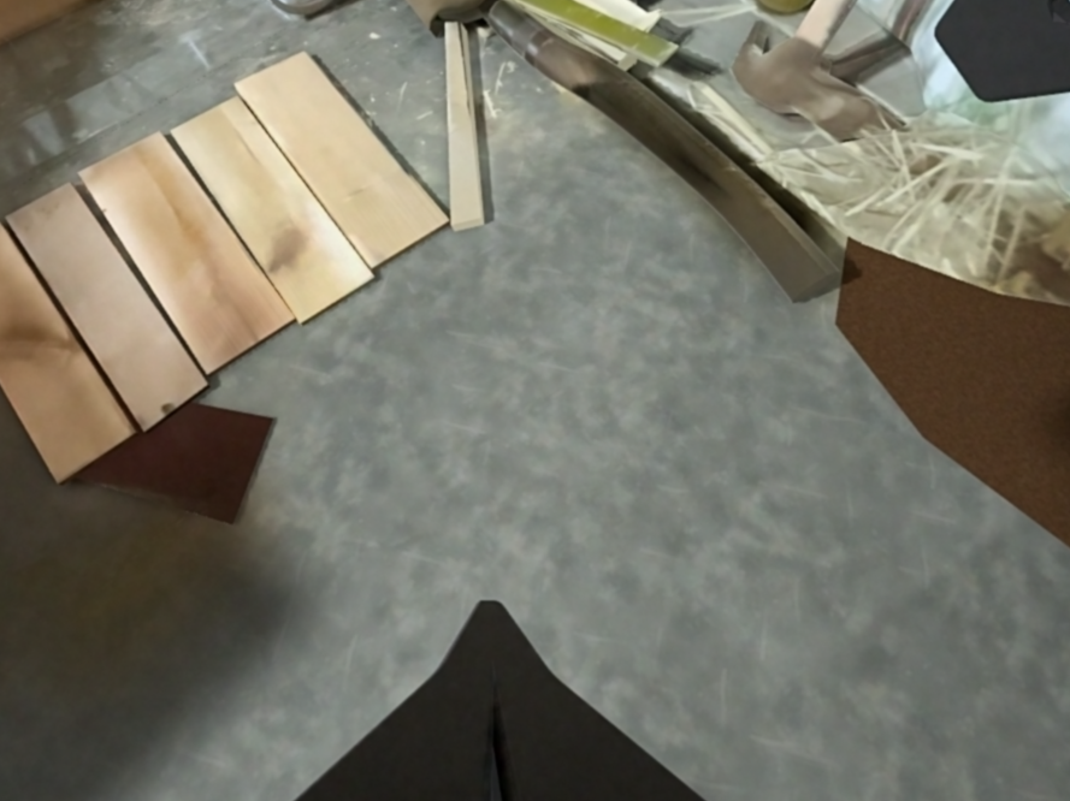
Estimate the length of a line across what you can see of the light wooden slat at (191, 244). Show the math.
Real span: about 6.9 cm
Endpoints: (144, 275), (226, 222)
Span in the image = sqrt((226 - 144)^2 + (275 - 222)^2) = 98 px
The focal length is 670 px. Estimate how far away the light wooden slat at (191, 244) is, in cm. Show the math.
Depth = focal length * real span / span in the image = 670 * 6.9 / 98 = 47.2 cm
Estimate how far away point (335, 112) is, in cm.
54.1
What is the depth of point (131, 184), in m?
0.51
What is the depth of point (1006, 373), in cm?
44.3
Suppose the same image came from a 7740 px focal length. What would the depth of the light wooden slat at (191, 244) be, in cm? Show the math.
Depth = focal length * real span / span in the image = 7740 * 6.9 / 98 = 545.0 cm
